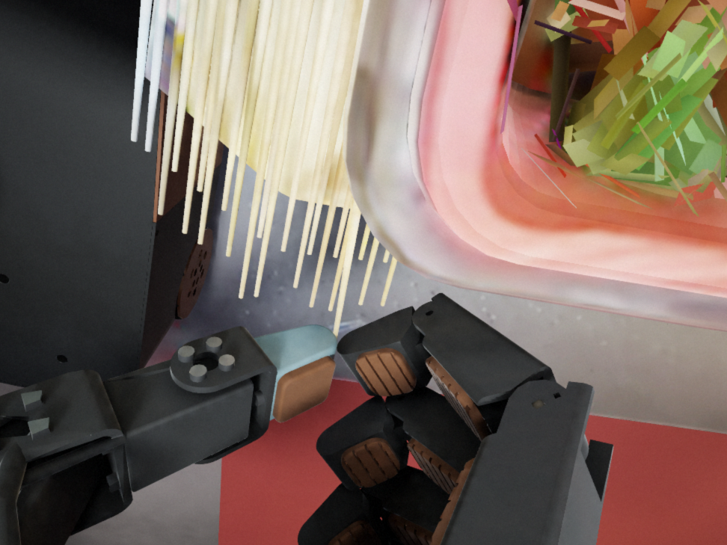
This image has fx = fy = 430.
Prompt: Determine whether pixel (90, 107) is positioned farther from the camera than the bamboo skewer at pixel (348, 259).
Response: yes

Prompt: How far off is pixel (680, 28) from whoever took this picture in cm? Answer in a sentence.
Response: Pixel (680, 28) sits about 4.6 cm away.

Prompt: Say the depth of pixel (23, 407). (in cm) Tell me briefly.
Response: 8.5 cm, roughly.

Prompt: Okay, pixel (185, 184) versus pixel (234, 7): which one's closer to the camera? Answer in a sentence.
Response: Pixel (234, 7) is the nearer one.

